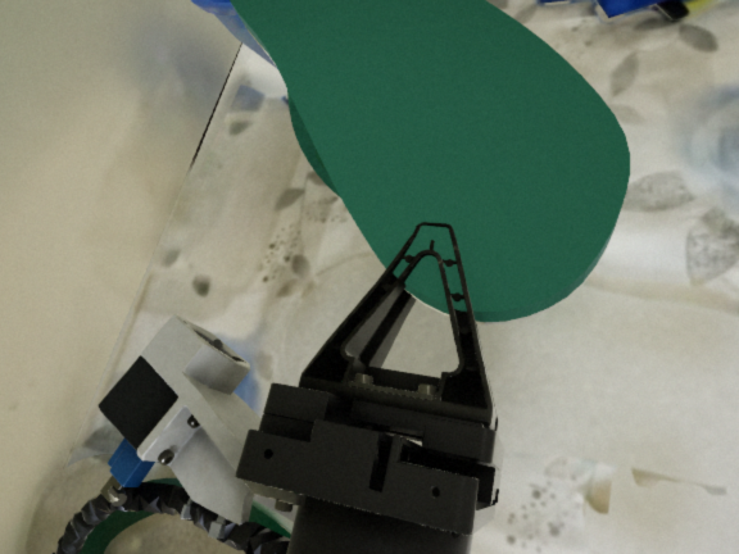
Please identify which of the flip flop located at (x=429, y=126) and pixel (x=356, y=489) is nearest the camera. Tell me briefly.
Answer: Closer: pixel (x=356, y=489)
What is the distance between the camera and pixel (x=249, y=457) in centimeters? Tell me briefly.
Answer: 13.9 cm from the camera.
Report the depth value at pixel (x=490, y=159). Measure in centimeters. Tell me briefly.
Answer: About 20.1 cm from the camera.
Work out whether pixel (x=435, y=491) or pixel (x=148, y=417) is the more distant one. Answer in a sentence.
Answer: That would be pixel (x=148, y=417).
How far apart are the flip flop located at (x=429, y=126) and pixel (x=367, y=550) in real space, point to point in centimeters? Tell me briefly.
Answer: 15.7 cm or so.
